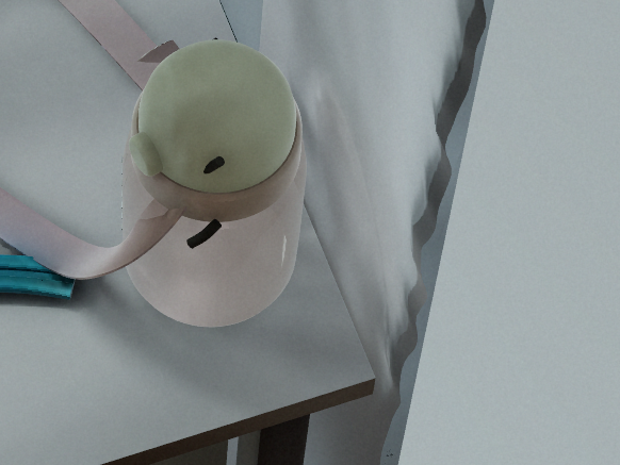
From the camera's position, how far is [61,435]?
1.518 meters

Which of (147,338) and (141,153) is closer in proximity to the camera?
(141,153)

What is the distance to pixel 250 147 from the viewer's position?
1.413 metres

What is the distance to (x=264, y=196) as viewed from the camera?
56.79 inches

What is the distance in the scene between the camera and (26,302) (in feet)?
5.098

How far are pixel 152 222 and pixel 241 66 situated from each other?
3.80 inches

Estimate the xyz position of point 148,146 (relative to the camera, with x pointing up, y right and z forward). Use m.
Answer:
(0.042, -0.079, 1.423)

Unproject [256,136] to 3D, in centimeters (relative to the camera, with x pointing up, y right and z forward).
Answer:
(4.6, -2.6, 141.3)

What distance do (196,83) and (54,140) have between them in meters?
0.206

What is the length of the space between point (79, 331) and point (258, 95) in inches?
7.93

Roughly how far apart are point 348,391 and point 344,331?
0.033m

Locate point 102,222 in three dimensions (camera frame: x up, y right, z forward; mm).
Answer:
(5, -112, 1580)

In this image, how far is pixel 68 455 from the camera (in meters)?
1.513

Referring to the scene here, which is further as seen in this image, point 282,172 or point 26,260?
point 26,260

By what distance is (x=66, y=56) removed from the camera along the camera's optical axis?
162.8 cm

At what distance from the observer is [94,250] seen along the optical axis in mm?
1540

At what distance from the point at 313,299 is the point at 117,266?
132 millimetres

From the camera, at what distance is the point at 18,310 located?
1.552 metres

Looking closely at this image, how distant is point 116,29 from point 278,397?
243 mm

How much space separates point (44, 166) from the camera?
1594 millimetres
